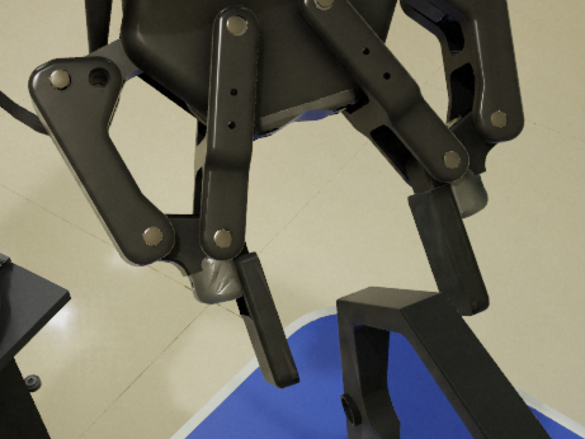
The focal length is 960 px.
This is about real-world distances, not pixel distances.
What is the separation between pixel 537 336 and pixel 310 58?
1539mm

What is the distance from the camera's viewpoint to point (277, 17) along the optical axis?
0.267m

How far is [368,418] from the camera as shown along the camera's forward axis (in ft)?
0.919

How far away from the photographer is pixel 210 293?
26.1cm

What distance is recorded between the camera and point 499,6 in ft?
0.915

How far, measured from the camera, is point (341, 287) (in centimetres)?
183.4

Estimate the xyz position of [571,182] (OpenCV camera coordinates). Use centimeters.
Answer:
(58.0, -7.8, 199.2)

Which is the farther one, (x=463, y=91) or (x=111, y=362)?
(x=111, y=362)

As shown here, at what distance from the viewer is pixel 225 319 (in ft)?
5.902

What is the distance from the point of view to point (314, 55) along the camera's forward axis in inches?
10.59

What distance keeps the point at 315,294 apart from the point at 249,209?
0.273m

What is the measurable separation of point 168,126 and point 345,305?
6.529 feet

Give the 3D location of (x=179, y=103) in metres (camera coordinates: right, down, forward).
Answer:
(-0.033, -0.033, 0.276)

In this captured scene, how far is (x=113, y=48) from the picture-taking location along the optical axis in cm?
26.4

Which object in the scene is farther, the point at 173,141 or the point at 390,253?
the point at 173,141

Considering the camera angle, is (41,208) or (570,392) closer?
(570,392)

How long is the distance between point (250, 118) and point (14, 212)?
6.153 feet

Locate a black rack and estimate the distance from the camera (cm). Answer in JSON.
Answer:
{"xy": [452, 340], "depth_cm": 20.4}
